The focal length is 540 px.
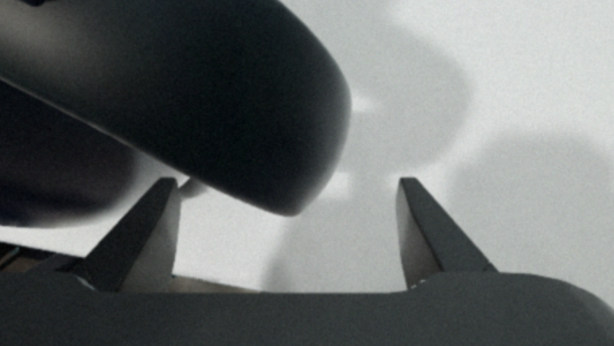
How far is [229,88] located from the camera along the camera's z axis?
0.090m

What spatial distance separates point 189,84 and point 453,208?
21.9 centimetres

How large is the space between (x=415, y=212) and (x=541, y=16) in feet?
0.708

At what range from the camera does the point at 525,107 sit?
288 millimetres

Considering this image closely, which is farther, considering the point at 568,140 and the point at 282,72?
the point at 568,140

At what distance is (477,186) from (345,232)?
0.073 meters

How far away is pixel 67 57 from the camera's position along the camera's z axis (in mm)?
81

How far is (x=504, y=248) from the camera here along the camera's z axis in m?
0.281

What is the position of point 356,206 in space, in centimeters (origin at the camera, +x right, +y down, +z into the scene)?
(2.5, 1.7, 28.1)

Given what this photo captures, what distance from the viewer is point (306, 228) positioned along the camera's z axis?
280 mm

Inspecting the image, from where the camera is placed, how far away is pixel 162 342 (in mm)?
25

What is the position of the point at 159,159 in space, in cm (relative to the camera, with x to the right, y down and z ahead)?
(-2.6, -0.2, 9.4)

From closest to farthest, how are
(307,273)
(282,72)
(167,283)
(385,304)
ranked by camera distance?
(385,304) → (282,72) → (167,283) → (307,273)

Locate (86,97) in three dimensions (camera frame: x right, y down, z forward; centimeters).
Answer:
(-3.4, -1.2, 8.3)

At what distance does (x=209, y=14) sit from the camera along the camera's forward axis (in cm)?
8.7

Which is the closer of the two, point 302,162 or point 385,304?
point 385,304

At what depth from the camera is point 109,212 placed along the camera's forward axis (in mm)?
216

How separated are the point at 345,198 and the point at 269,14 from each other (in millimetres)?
193

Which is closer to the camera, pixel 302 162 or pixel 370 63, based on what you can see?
pixel 302 162

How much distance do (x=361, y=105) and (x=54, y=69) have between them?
21.6 cm

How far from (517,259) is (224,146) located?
228mm

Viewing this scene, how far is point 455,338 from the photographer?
0.083 ft

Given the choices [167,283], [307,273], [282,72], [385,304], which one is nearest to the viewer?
[385,304]
